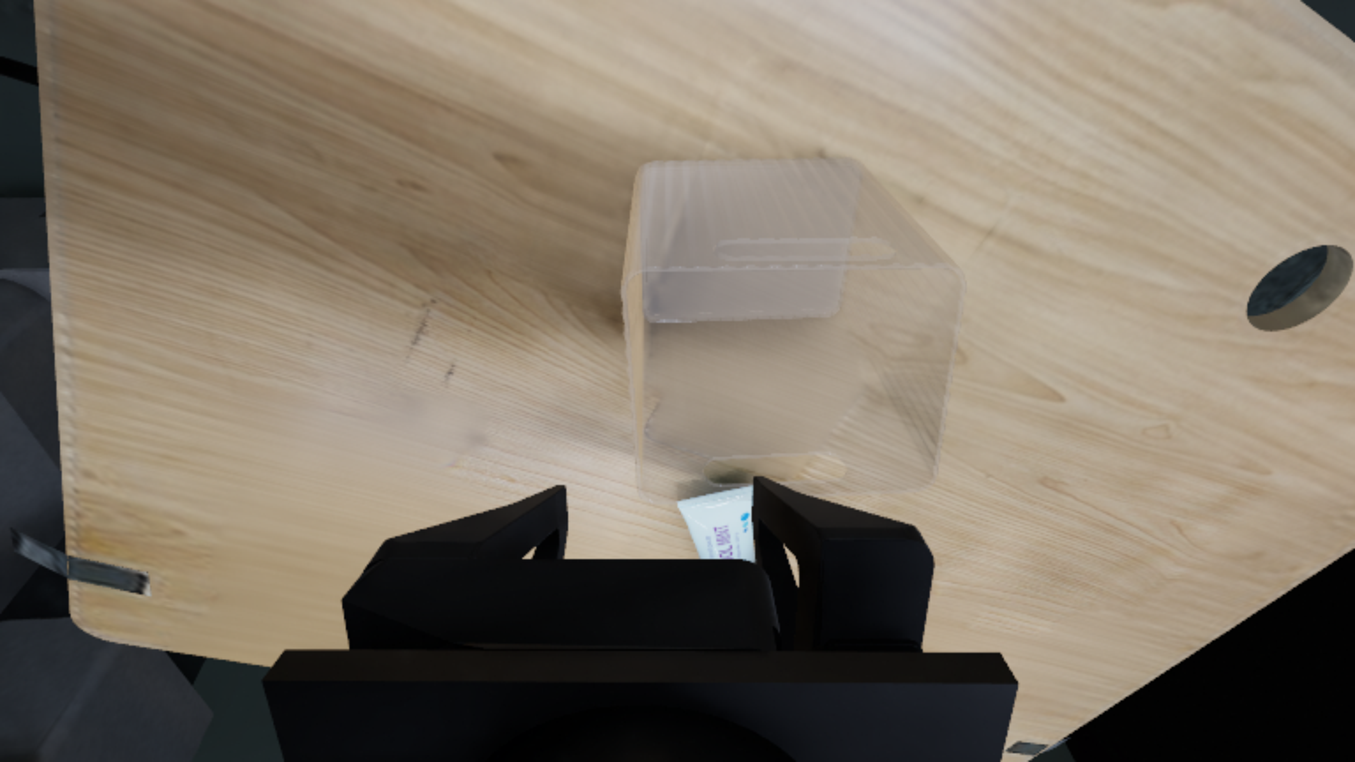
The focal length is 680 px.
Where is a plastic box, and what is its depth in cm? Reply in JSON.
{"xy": [844, 309], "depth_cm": 32.7}
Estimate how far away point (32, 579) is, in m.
0.598
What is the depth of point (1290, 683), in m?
1.203
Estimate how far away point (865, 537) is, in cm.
11.9
